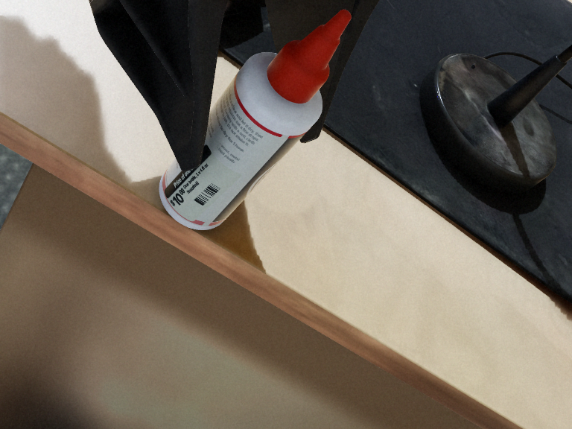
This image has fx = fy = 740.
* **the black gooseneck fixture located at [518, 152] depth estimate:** 548 millimeters
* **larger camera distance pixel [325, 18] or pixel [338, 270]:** pixel [338, 270]
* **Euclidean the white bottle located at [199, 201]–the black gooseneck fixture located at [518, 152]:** 282 millimeters
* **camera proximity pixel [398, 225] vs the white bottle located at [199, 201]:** the white bottle located at [199, 201]
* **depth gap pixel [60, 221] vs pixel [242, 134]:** 104 millimeters
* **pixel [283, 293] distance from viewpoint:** 411 millimeters
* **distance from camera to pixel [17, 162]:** 1236 millimeters
